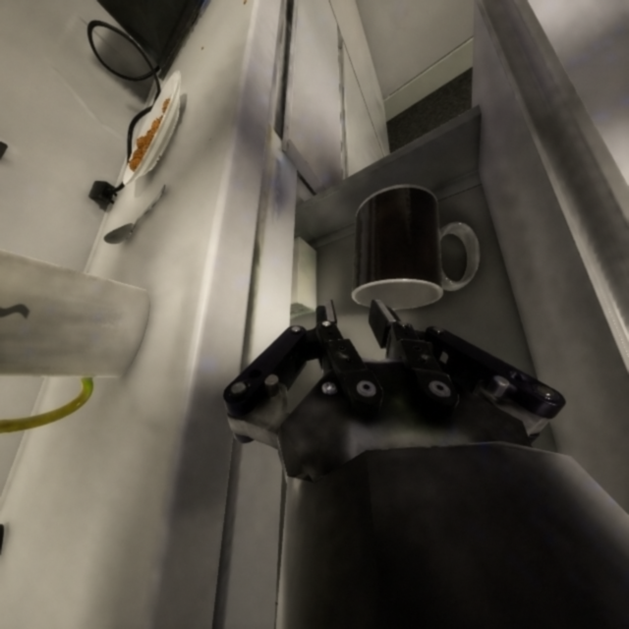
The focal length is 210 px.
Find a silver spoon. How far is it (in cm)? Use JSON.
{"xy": [124, 230], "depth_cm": 30.5}
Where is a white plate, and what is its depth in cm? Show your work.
Position in the image: (157, 147)
Endpoints: (132, 181), (179, 86)
Size in the image = √((179 − 132)² + (181 − 86)²) = 106 px
Physical size ≈ 14.5 cm
Distance = focal length × physical size / size in the image = 210 × 14.5 / 106 = 28.7 cm
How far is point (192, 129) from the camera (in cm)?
24.8
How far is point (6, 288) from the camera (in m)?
0.119
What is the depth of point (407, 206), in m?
0.191
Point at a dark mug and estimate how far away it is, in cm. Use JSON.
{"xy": [411, 250], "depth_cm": 18.0}
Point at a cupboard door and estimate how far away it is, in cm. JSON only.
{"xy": [347, 14], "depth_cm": 65.9}
